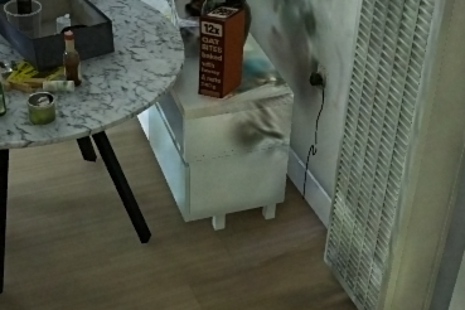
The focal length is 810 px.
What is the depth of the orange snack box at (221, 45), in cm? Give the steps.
True size ~ 31.8 cm
Endpoints: (220, 98), (222, 5)
Size in the image = sqrt((222 - 220)**2 + (98 - 5)**2) = 93 px
Distance from the camera = focal length * true size / size in the image = 810 * 31.8 / 93 = 277.0 cm
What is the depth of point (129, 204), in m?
2.969
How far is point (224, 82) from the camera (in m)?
2.785
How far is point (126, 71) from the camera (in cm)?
264.6
